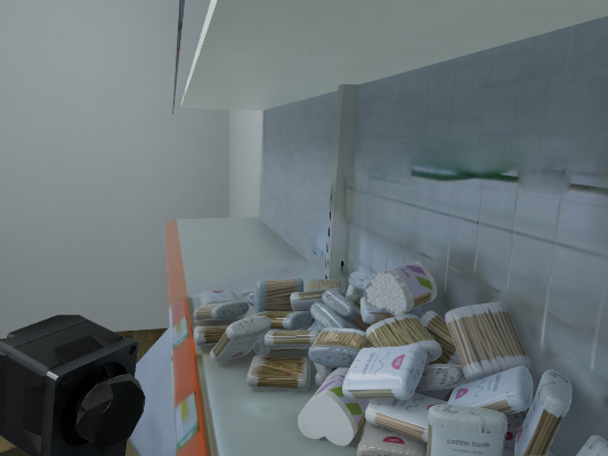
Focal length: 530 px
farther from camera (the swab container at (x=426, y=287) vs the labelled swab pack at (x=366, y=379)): the swab container
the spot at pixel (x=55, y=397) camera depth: 116 mm
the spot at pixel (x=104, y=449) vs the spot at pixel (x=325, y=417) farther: the spot at pixel (x=325, y=417)
